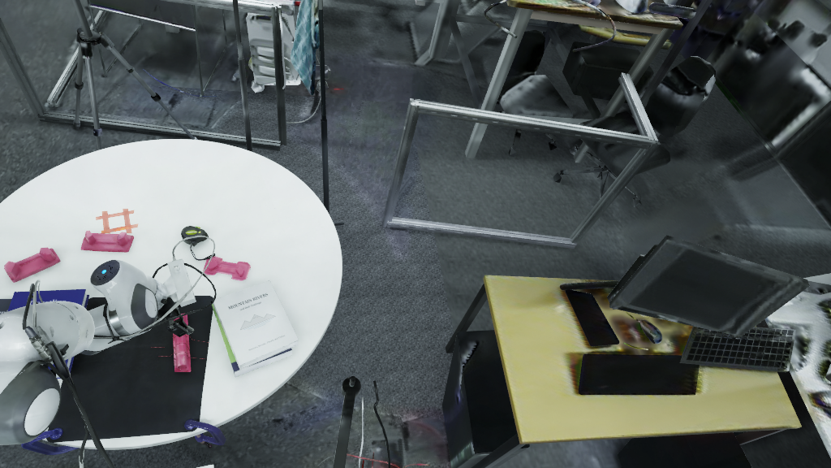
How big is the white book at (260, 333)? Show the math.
Actual size ≈ 23.7 cm
Opposite edges: (242, 290), (270, 357)
Size in pixels = √((270 - 242)² + (357 - 290)²) = 73 px
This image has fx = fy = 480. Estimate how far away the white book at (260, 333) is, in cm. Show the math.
Distance = focal length × actual size / size in pixels = 480 × 23.7 / 73 = 155.8 cm
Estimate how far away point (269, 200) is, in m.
1.88
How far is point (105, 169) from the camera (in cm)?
181.0
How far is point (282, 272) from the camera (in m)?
1.70
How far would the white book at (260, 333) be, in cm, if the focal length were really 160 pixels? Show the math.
Distance = focal length × actual size / size in pixels = 160 × 23.7 / 73 = 51.9 cm
